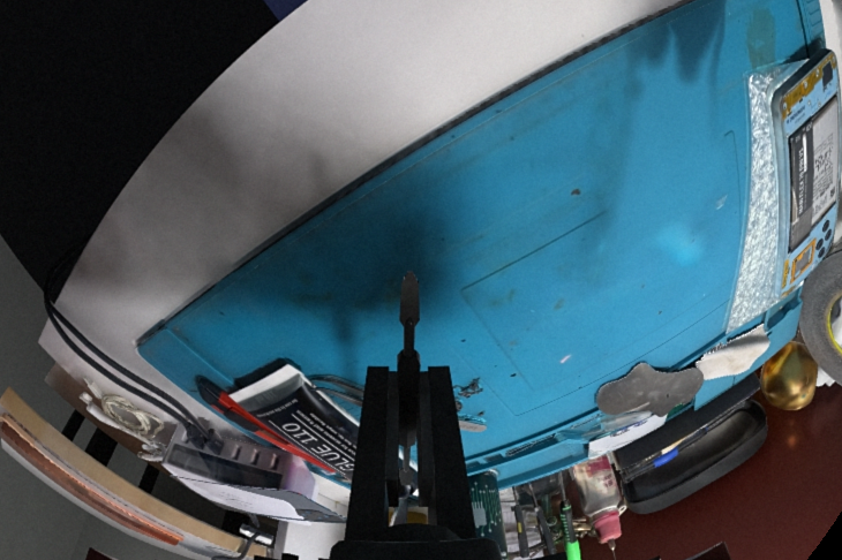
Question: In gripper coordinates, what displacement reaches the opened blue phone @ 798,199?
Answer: 21.5 cm right, 6.4 cm up, 3.3 cm forward

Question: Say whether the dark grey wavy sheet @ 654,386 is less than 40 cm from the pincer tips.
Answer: yes

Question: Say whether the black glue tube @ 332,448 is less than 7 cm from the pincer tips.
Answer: no

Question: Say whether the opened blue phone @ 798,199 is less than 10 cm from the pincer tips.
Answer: no

